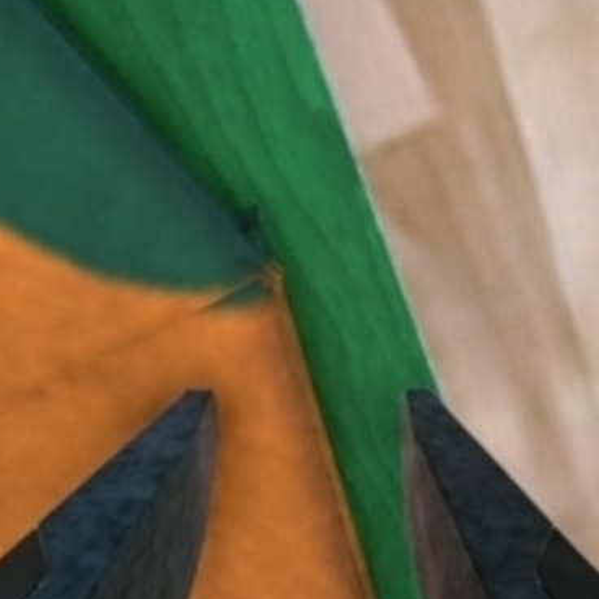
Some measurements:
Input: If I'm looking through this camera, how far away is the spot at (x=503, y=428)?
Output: Close to 201 mm.
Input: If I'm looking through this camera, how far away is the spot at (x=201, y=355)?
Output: Close to 97 mm.
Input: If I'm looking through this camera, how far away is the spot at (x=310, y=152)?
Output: Close to 92 mm.
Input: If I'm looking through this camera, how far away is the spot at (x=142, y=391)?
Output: Close to 99 mm.
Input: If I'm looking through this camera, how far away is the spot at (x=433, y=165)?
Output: Close to 169 mm.
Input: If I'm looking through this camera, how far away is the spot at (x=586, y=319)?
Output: Close to 184 mm.
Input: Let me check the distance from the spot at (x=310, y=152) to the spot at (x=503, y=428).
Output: 144 mm or so.
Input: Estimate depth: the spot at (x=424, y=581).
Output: About 81 mm from the camera.
